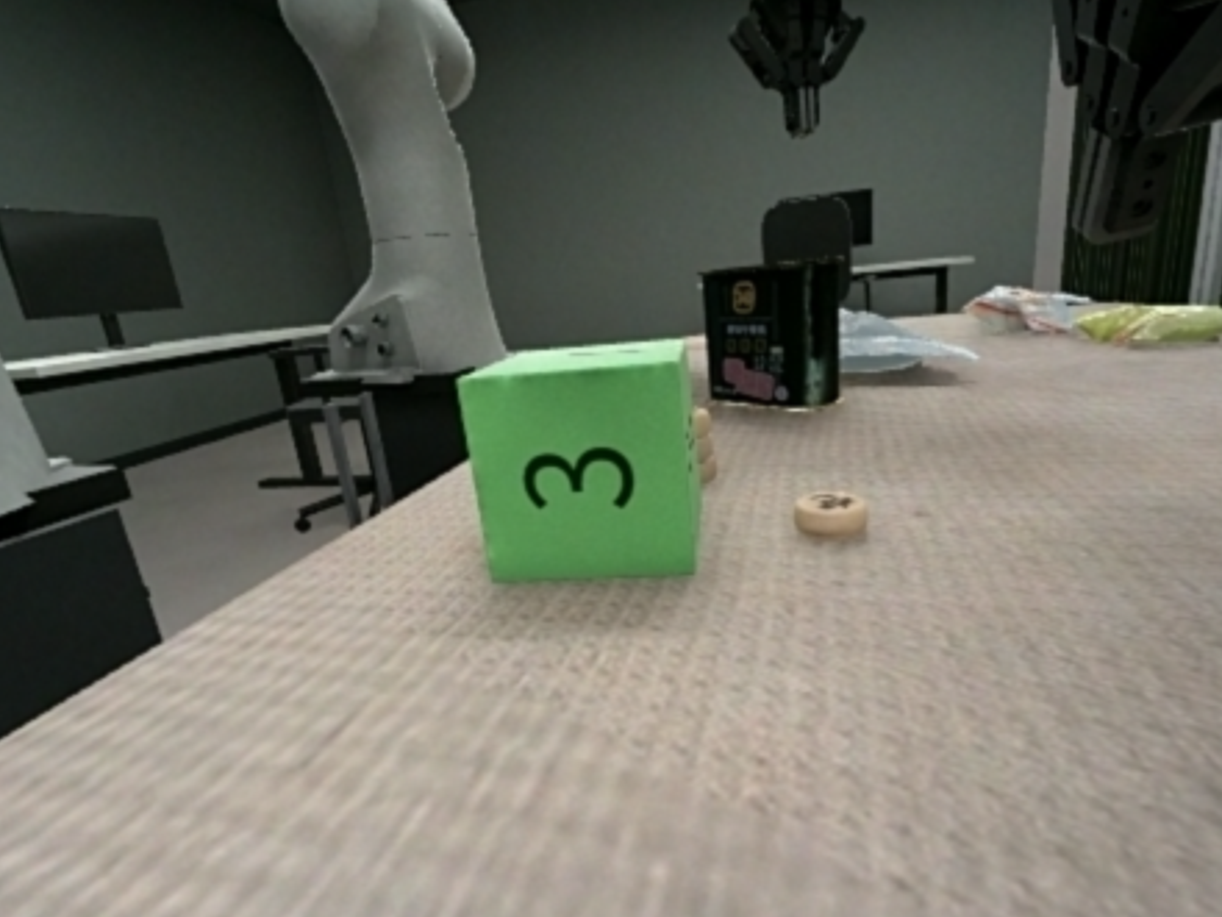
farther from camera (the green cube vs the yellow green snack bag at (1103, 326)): yellow green snack bag
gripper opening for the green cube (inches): 2.9
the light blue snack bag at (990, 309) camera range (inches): 26.5
